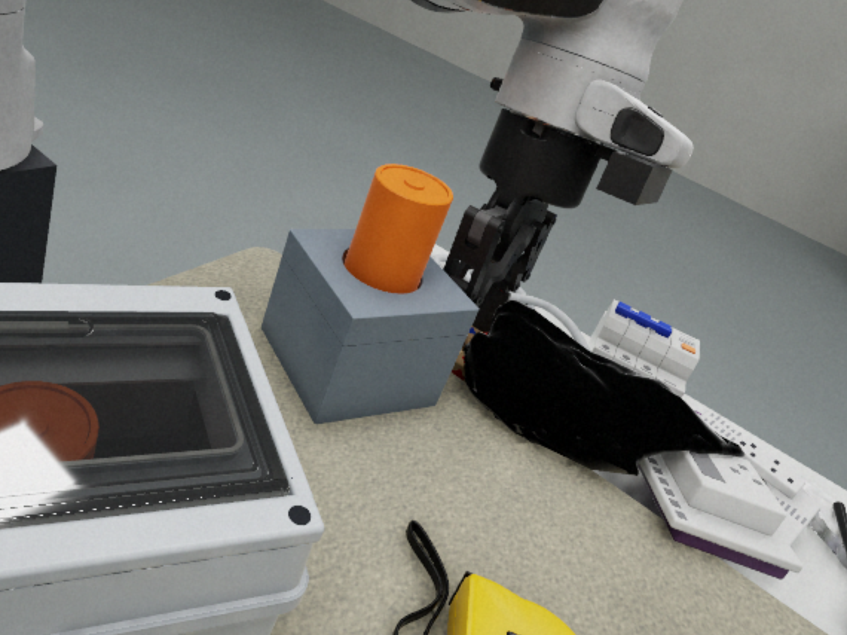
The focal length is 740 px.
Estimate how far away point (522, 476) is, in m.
0.451
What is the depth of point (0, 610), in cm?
21.7
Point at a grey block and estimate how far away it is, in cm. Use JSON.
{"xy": [404, 363], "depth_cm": 44.6}
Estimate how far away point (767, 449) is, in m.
0.640
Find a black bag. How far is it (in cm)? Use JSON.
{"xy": [504, 379], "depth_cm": 47.7}
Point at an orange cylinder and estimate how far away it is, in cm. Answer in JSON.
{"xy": [394, 201], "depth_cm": 41.6}
